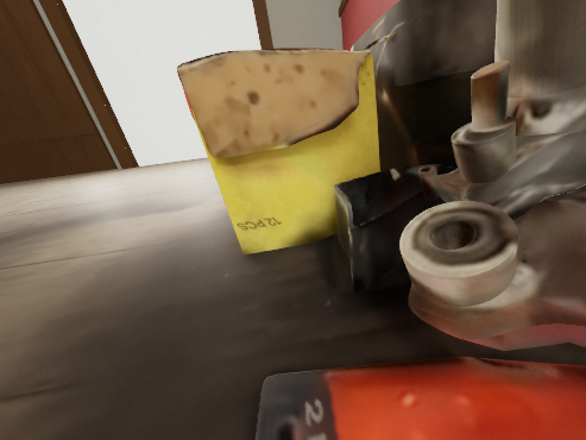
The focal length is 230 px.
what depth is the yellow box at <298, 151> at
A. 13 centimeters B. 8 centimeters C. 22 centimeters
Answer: C
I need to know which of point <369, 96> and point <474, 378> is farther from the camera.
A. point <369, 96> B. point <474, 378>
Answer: A
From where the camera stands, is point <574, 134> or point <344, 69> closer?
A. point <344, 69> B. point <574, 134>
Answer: B
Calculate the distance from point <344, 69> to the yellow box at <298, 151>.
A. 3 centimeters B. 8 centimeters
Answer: B
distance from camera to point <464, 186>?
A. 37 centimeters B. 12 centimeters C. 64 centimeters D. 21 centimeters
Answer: B
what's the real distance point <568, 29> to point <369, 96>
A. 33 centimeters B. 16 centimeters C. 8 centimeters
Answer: B
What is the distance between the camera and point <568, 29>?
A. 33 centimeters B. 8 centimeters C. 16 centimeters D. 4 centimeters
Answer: B
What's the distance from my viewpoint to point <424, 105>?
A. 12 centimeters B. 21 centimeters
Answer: B
